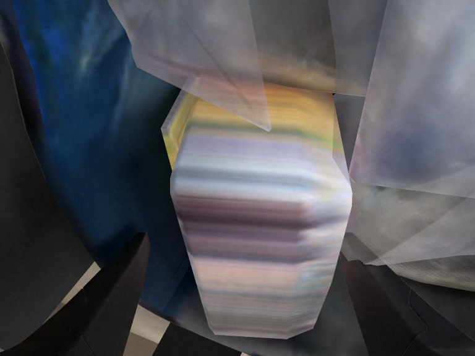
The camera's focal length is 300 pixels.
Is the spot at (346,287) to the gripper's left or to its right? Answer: Right
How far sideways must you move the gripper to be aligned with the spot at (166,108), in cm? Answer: Left: 3.7 cm
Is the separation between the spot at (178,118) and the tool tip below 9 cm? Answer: Yes
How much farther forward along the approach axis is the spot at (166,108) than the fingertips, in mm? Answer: About 39 mm
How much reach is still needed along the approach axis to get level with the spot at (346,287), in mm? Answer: About 7 mm
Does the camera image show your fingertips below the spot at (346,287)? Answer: No
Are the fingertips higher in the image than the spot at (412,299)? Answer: Yes
